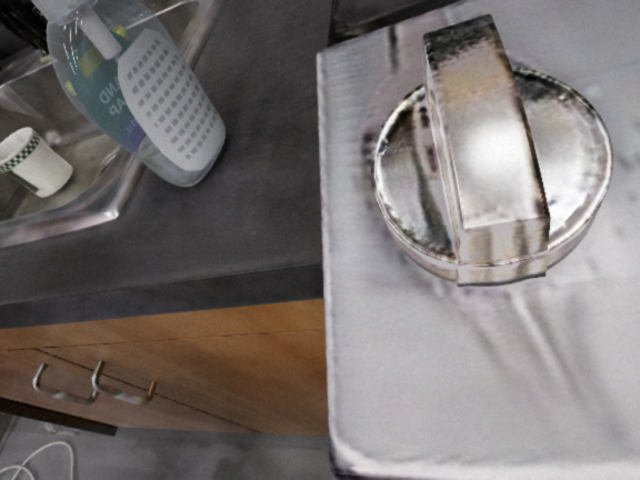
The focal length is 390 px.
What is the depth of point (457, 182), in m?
0.066
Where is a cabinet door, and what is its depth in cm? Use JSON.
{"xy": [277, 366], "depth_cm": 44.2}
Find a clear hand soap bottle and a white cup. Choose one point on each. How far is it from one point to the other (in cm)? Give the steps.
Clear hand soap bottle: pixel (155, 89), depth ≈ 22.7 cm
White cup: pixel (36, 166), depth ≈ 61.3 cm
Gap across the image ≈ 34.6 cm
Depth gap = 61.3 - 22.7 = 38.6 cm
Straight-line distance = √(gap across the image² + depth gap²) = √(34.6² + 38.6²) = 51.8 cm
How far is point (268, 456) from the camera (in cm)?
100.6
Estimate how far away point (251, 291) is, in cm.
22.7
